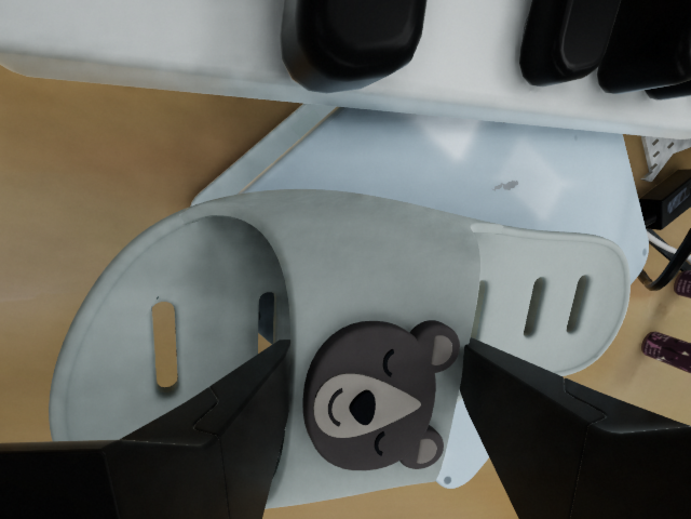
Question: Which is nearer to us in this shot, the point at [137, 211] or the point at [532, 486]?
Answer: point at [532, 486]

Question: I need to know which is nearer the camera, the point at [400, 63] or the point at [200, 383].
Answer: point at [400, 63]

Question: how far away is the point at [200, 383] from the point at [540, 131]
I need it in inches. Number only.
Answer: 8.2

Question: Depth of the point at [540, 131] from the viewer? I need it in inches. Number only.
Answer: 7.5

